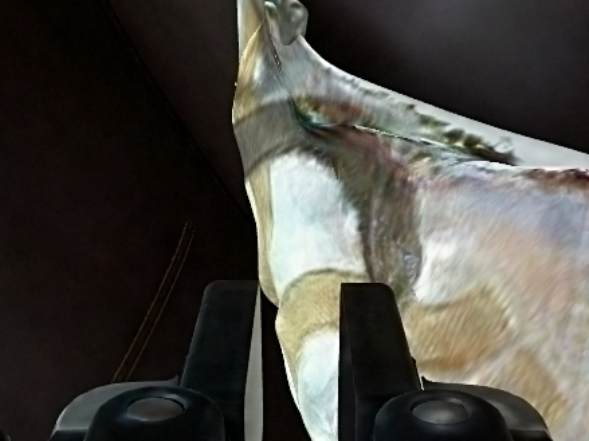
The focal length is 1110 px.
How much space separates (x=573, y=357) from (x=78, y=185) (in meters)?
0.263

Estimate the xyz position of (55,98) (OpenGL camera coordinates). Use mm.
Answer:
(-103, 52, -478)

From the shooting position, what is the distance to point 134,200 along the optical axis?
0.505 meters

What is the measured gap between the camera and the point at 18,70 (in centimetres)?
46.4

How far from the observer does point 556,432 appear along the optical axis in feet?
0.886

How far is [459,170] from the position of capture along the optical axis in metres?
0.326

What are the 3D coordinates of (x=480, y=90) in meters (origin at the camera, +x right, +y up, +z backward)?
(0.067, 0.047, -0.399)

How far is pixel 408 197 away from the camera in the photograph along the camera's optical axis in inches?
13.12

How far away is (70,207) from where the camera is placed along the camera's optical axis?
471 mm

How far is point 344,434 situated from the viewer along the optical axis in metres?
0.130

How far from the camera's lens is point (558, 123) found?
1.299 ft

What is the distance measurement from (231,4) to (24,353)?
16.0 centimetres

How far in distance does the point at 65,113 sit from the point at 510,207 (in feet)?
0.770

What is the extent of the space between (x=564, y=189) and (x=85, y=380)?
23.3 centimetres

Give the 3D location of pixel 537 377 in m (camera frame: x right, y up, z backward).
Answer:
(0.062, -0.040, -0.279)

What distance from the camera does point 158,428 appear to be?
0.095m
